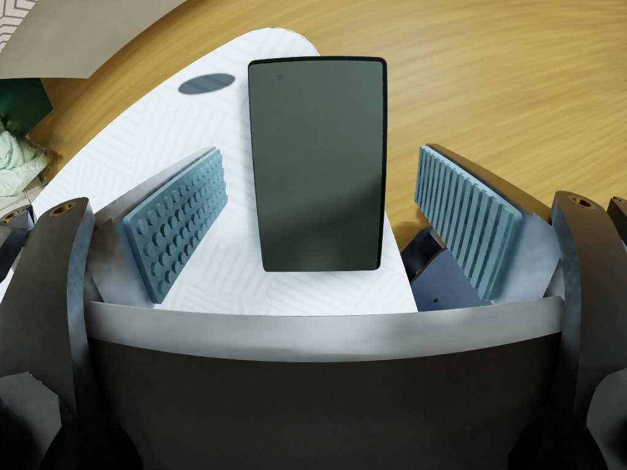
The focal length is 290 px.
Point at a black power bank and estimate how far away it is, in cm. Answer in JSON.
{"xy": [333, 167], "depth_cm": 10.5}
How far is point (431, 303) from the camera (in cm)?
64.9
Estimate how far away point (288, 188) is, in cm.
10.8
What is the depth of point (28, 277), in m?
0.02
